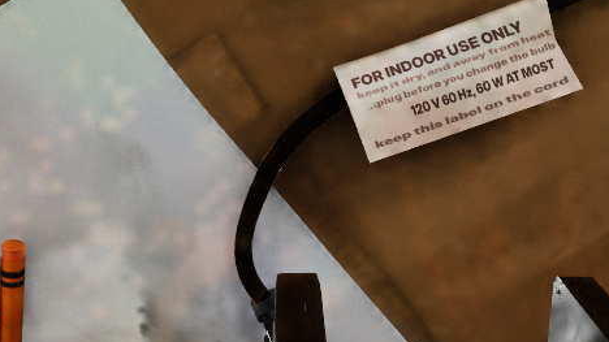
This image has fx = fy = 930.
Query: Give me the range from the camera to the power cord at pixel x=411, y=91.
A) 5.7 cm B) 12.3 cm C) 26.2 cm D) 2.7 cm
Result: C)
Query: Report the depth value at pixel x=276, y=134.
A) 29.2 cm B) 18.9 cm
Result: A)
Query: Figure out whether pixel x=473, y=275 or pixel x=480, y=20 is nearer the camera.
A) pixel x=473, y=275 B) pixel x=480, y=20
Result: B)
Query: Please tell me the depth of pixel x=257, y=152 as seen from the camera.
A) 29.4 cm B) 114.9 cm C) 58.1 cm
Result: A)
